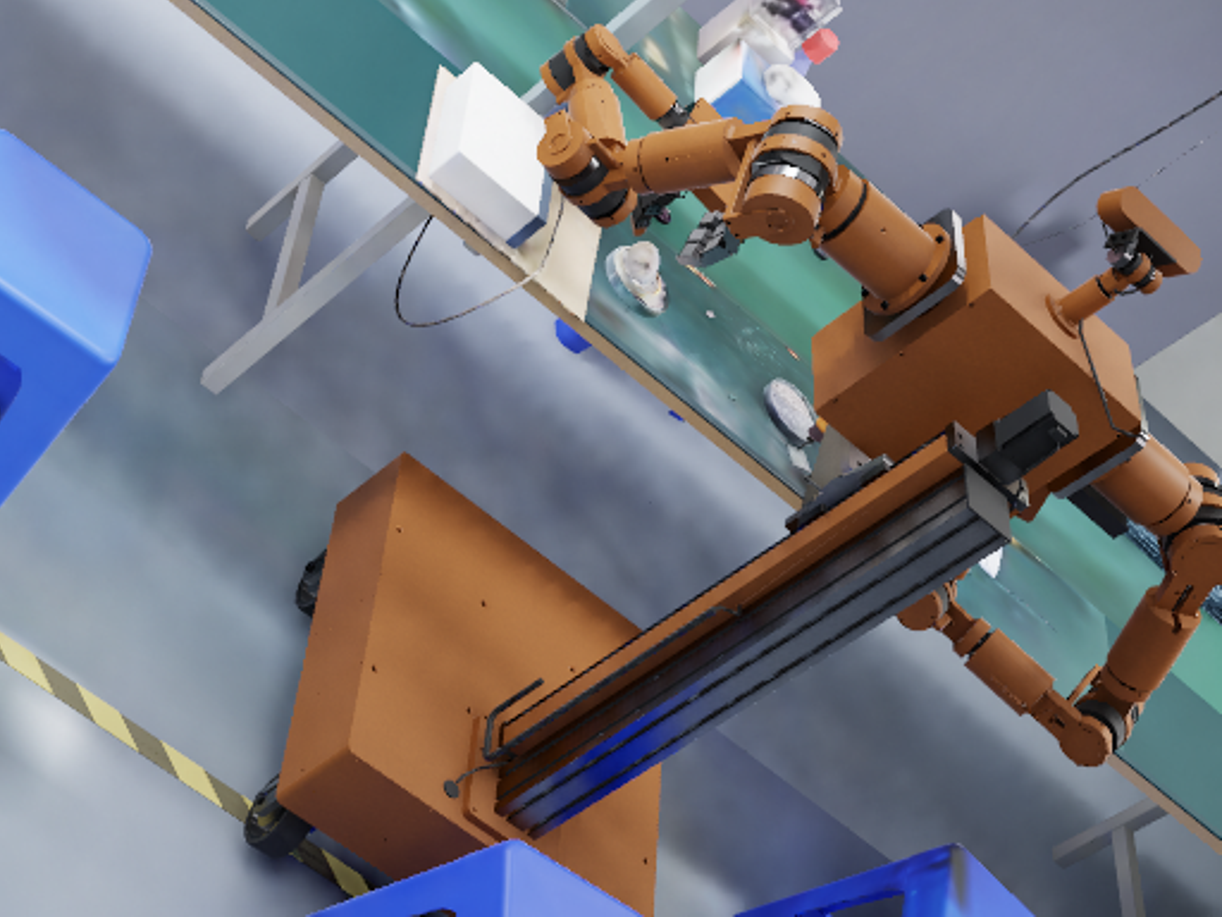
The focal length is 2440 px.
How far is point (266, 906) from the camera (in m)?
3.480
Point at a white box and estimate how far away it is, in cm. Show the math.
Position in the image: (473, 158)
Edge pixels: (441, 110), (549, 202)
Size in pixels = √((549 − 441)² + (202 − 110)²) = 142 px
Actual size ≈ 20.9 cm
Depth = focal length × actual size ÷ size in pixels = 2440 × 20.9 ÷ 142 = 359.1 cm
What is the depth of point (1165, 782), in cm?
400.3
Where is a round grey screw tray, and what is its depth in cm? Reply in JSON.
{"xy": [786, 423], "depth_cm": 374.3}
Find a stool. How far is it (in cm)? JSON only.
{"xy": [3, 287], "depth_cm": 310.2}
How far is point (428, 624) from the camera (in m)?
3.559
